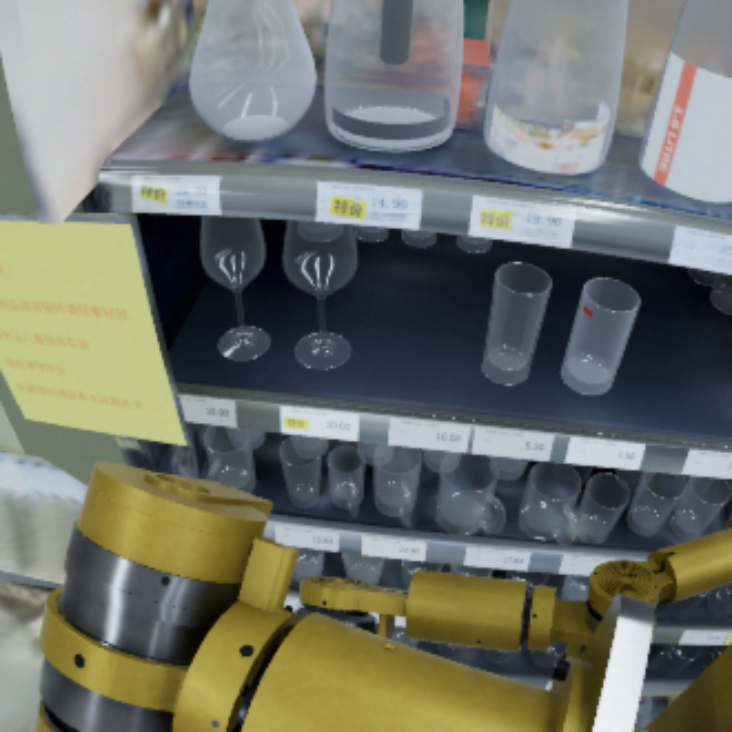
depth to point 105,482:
0.298 metres.
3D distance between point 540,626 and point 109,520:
0.396 metres.
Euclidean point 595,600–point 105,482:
0.411 metres.
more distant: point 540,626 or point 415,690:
Point 540,626.
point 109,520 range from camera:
0.290 metres.
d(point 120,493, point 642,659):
0.232 metres.
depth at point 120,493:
0.291 metres.
